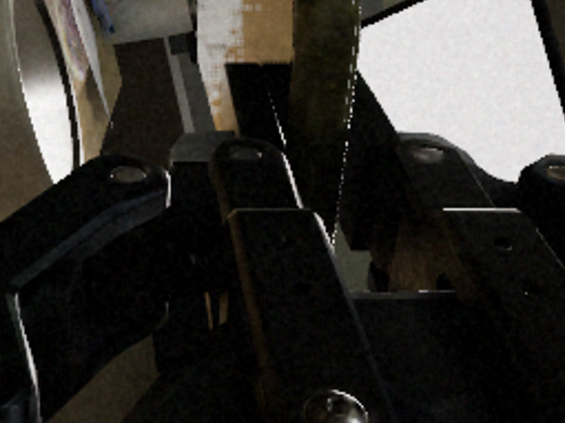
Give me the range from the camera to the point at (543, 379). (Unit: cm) 8.5 centimetres
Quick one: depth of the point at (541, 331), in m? 0.091 metres
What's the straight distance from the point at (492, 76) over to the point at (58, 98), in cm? 67.1 centimetres
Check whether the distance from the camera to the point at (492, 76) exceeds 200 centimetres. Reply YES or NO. NO
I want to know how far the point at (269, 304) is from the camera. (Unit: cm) 9.0 centimetres
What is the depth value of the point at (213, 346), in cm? 9.5 centimetres
